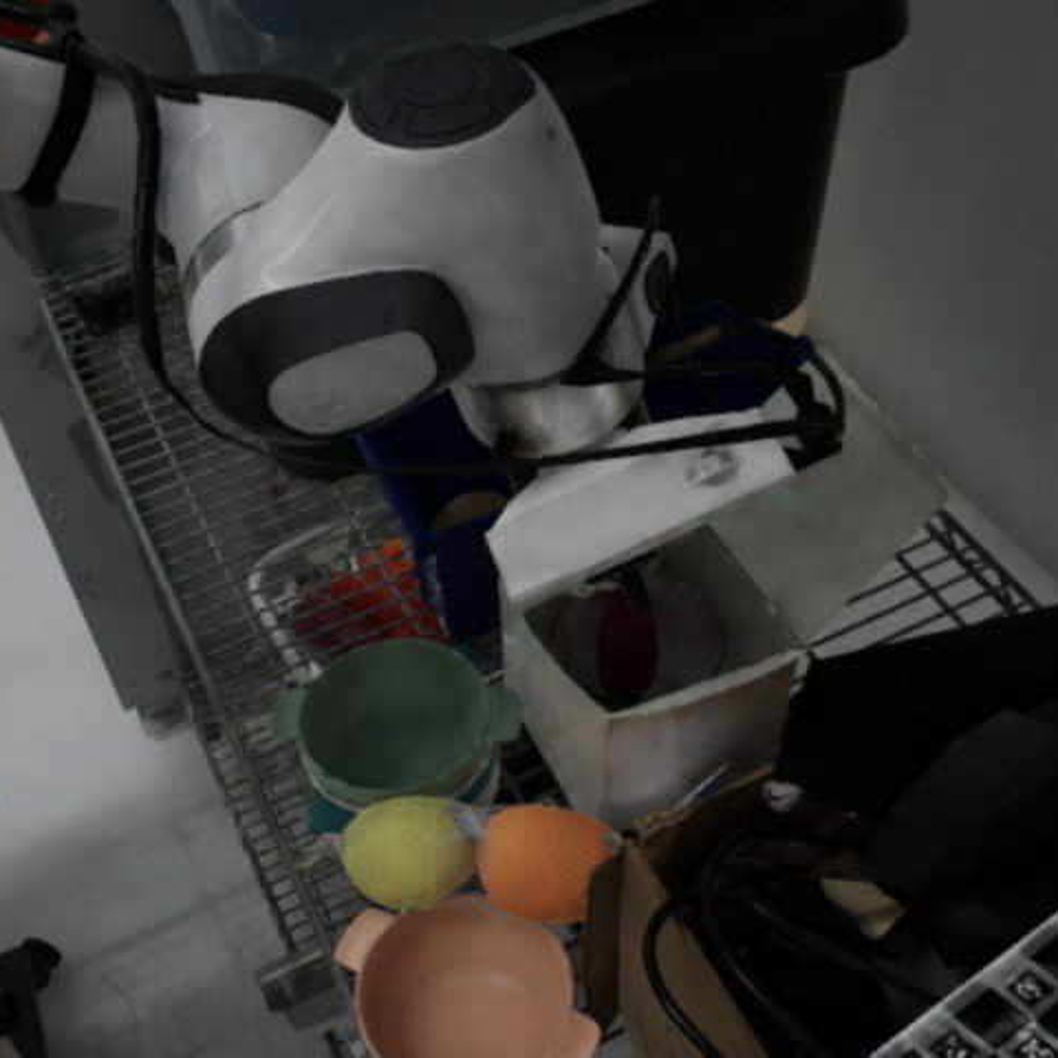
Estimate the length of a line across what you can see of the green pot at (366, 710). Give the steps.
Actual span: about 12.4 cm
Edges: (320, 784), (464, 657)
Span in the image = sqrt((464 - 320)^2 + (784 - 657)^2) = 192 px
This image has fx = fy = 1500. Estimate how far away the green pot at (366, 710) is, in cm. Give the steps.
Depth = focal length * actual span / span in the image = 1500 * 12.4 / 192 = 96.9 cm
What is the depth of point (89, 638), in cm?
206.7
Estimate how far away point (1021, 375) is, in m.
1.884
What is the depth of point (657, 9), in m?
1.048
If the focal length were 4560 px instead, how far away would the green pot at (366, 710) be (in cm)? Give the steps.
Depth = focal length * actual span / span in the image = 4560 * 12.4 / 192 = 294.5 cm
